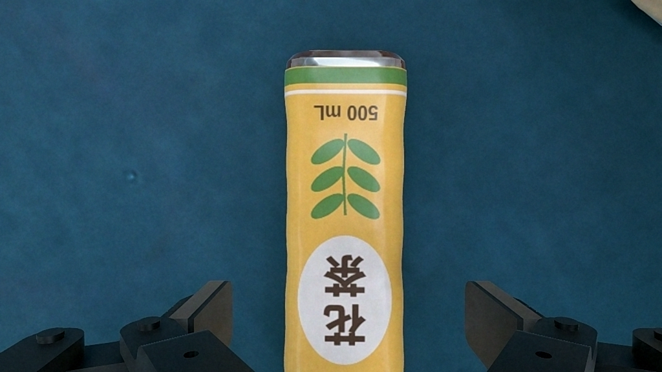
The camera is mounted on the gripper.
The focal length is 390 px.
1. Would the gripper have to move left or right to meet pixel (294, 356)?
left
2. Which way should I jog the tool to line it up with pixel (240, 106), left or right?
left
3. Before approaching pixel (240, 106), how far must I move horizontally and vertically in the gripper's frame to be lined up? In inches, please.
left by 2.3 in, then up by 3.3 in
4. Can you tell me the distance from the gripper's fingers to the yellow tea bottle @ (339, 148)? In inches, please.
2.6 in
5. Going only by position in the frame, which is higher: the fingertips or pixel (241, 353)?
the fingertips
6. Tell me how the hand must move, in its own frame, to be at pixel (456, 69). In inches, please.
right by 2.6 in, then up by 4.2 in, then forward by 3.5 in
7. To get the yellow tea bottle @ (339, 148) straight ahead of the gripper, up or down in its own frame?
up
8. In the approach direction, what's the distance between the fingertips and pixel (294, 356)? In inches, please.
1.4 in
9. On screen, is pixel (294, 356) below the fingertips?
yes
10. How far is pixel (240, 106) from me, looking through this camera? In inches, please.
8.9 in
